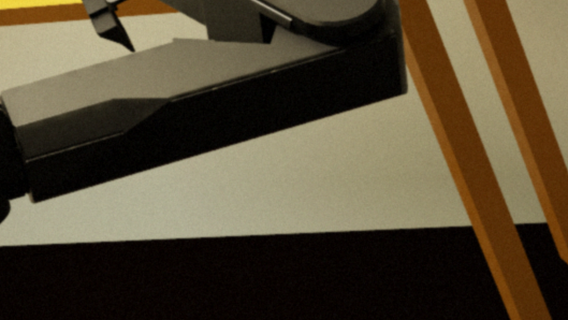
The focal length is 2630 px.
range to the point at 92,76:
2.2m.
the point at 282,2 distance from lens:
2.2m.
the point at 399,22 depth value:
2.2m.
